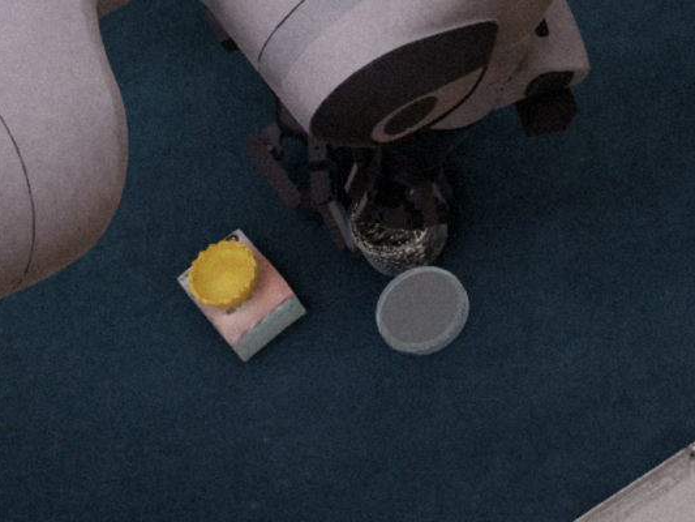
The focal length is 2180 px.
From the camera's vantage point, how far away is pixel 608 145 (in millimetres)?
1418

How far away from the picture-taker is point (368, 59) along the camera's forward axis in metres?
1.086

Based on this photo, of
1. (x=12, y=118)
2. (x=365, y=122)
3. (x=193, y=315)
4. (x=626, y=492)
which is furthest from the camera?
(x=193, y=315)

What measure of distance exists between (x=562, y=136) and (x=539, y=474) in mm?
241

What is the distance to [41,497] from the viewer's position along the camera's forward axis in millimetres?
1438

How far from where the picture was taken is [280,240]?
1472 millimetres

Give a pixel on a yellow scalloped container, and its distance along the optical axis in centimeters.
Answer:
(215,276), 144.0 centimeters

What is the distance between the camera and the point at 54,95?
0.947m

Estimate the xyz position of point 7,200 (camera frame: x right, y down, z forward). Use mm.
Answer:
(-143, -25, 918)

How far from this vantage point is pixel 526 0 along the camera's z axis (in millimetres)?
1130

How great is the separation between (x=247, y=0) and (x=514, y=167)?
369 millimetres

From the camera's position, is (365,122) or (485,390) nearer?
(365,122)

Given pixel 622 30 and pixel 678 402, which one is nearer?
pixel 678 402

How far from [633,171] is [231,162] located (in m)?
0.289

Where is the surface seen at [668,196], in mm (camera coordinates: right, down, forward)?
(203, -41, 1384)

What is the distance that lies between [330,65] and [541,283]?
34.1 centimetres

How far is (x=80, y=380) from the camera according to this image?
147.4 cm

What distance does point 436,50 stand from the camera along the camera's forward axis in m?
1.101
